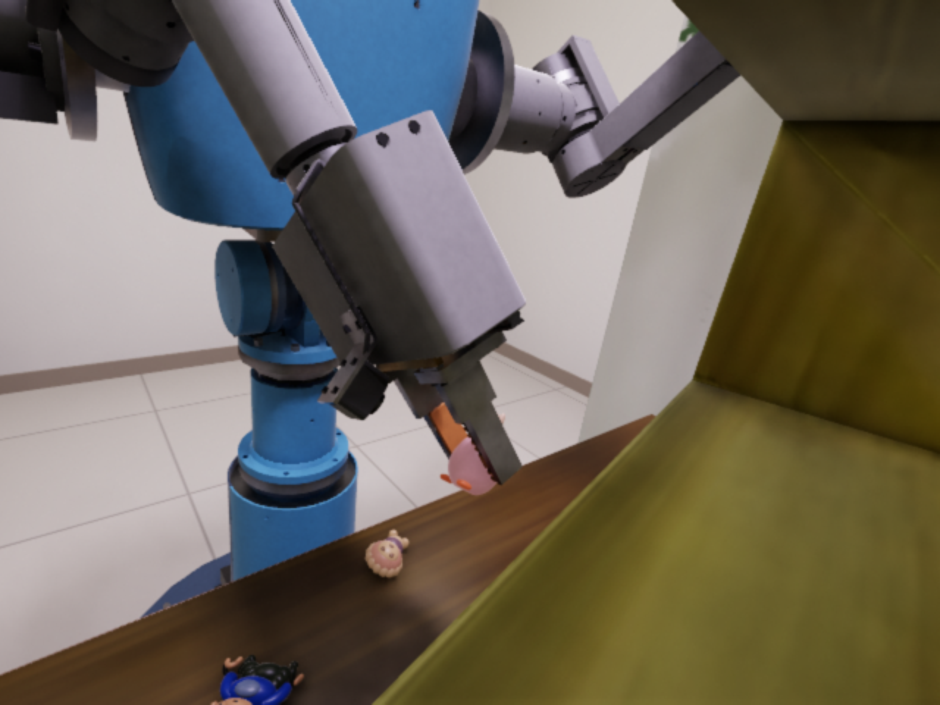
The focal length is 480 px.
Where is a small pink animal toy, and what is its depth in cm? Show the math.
Location: (472, 481)
Edge pixels: (452, 451), (476, 494)
Apparent size = sqrt((476 - 452)**2 + (494 - 451)**2) = 49 px
Actual size ~ 2.5 cm
Depth = focal length * actual size / apparent size = 480 * 2.5 / 49 = 24.5 cm
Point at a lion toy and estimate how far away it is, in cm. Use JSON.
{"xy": [389, 548], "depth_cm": 35.8}
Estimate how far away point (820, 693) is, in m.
0.128
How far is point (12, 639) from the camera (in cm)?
103.0
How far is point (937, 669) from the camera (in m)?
0.138
